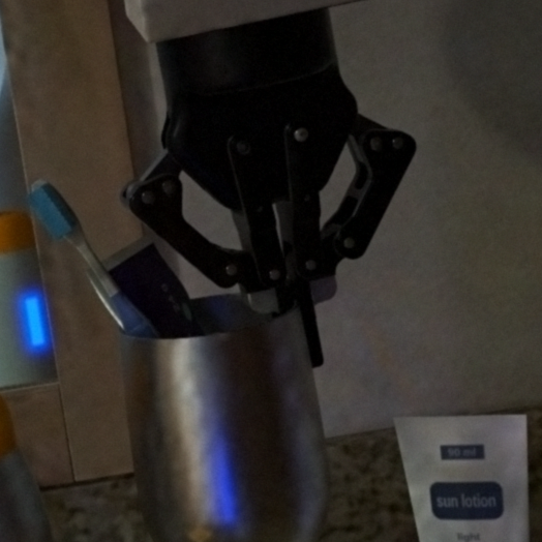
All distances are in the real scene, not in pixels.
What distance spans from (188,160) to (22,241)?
0.29 m

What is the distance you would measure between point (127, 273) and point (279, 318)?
0.08 metres

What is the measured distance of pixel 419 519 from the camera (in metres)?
0.83

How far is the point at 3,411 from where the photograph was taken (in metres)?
0.82

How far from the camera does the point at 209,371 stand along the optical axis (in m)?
0.77

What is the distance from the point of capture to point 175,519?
0.79 metres

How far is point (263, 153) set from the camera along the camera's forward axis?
0.79 metres

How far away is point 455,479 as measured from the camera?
0.82 meters

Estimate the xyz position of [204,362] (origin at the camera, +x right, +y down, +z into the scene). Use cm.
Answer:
(-2.7, 3.8, 77.3)

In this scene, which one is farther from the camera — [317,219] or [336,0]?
[317,219]

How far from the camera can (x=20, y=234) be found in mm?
1051

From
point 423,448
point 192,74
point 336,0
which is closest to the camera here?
point 336,0

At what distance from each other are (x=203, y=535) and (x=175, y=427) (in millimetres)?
47

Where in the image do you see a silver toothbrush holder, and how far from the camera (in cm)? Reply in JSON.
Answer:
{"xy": [262, 445], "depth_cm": 78.1}

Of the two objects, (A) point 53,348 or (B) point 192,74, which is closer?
(B) point 192,74

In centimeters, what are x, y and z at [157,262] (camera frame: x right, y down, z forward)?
(-5.1, -0.4, 83.9)

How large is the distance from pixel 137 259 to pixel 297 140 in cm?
9.5

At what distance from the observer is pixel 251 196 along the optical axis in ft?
2.59
